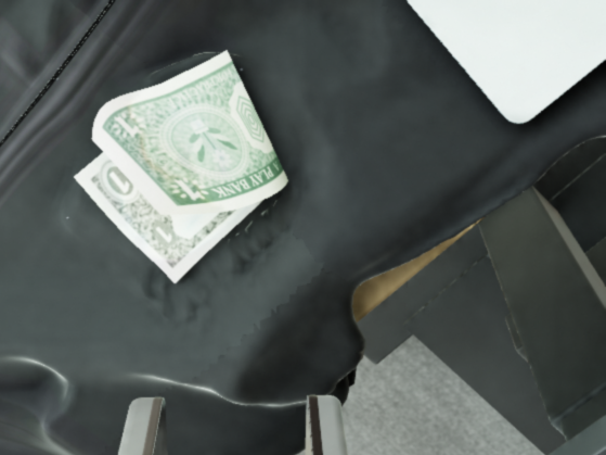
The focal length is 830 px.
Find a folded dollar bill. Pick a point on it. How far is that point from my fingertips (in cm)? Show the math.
Where the fingertips would meet: at (235, 436), depth ≈ 16.2 cm
Folded dollar bill: at (145, 172), depth ≈ 34.8 cm
Forward = object depth - fingertip depth = 34.8 - 16.2 = 18.6 cm
Right of the fingertips ≈ -4.3 cm
Down from the fingertips ≈ -7.2 cm
Total distance = √(forward² + right² + down²) = √(18.6² + (-4.3)² + (-7.2)²) = 20.4 cm
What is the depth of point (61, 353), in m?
0.413
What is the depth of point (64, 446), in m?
0.434
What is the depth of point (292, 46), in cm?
36.5
